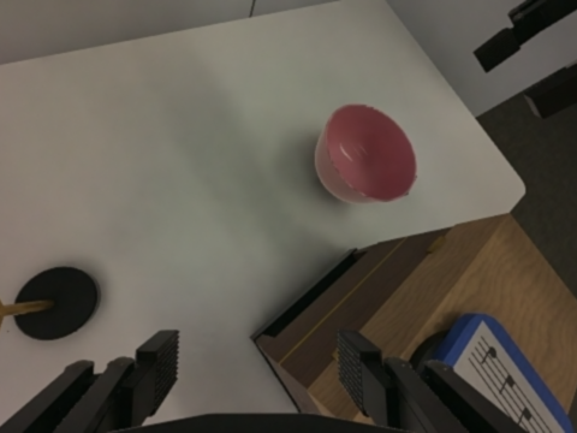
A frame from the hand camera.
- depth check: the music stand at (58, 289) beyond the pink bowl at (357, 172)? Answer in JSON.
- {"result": false}
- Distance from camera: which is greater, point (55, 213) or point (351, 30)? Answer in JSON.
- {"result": "point (351, 30)"}
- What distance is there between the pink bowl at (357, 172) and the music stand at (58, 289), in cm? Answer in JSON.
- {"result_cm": 42.7}
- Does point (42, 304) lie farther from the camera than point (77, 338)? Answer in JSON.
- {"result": false}
